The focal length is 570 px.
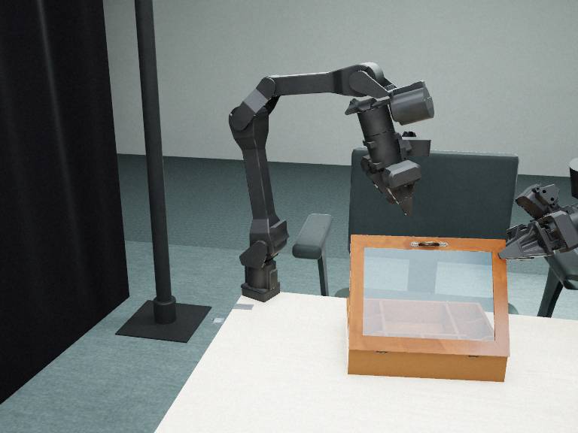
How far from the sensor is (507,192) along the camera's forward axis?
4.956 ft

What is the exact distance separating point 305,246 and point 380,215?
0.345 meters

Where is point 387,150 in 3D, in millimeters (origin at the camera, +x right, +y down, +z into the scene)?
(177, -118, 1025)

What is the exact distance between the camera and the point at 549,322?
1.145 metres

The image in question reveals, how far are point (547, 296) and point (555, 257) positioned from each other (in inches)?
3.73

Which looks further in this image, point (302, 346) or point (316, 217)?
point (316, 217)

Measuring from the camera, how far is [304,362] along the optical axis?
1.003 meters

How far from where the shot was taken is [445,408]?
88.5 centimetres

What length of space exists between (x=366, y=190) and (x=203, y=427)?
0.897m

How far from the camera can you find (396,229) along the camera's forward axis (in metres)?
1.596

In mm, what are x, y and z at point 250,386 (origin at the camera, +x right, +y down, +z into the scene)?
(-62, 279, 937)

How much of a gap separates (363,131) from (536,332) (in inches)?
20.38

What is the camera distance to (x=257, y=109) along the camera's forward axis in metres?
1.086

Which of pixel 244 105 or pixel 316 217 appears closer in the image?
pixel 244 105

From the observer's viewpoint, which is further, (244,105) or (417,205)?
(417,205)

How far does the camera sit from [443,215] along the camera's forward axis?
61.41 inches

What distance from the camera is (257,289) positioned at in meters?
1.219
